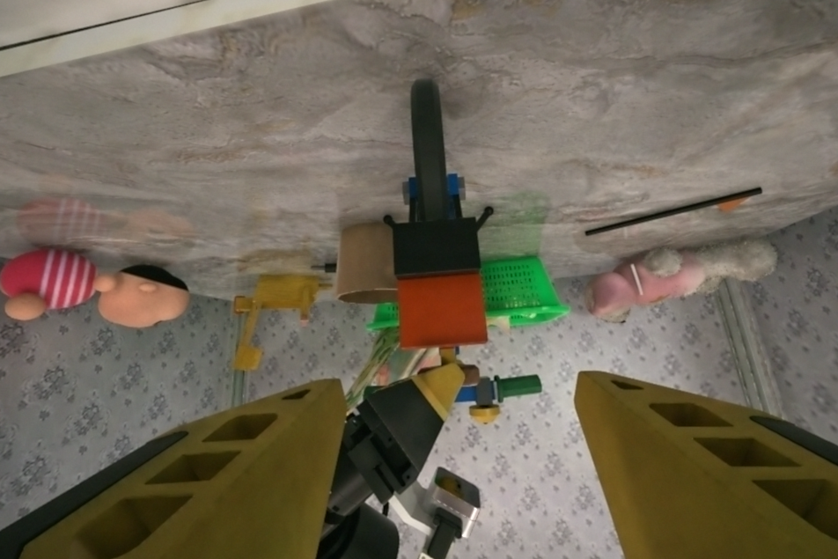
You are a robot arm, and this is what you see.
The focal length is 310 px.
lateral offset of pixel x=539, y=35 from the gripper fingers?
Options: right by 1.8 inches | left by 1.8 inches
right by 1.8 inches
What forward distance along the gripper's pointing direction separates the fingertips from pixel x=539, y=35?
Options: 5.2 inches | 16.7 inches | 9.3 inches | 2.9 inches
5.2 inches
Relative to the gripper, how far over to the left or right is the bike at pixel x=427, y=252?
Left by 0.4 inches.
